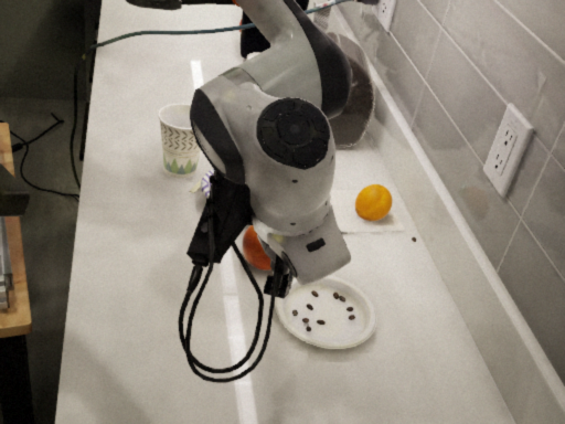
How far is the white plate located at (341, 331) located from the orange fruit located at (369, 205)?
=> 283 mm or so.
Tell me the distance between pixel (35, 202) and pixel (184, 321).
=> It's about 1714 mm.
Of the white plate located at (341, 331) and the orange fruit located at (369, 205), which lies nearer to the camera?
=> The white plate is nearer the lens.
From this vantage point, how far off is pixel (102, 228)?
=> Roughly 1088 mm.
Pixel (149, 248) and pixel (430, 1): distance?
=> Roughly 663 mm in a straight line.
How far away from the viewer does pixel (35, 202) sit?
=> Somewhere near 2476 mm.
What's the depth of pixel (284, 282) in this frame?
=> The depth is 832 mm.
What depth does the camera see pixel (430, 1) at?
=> I'd estimate 1218 mm.
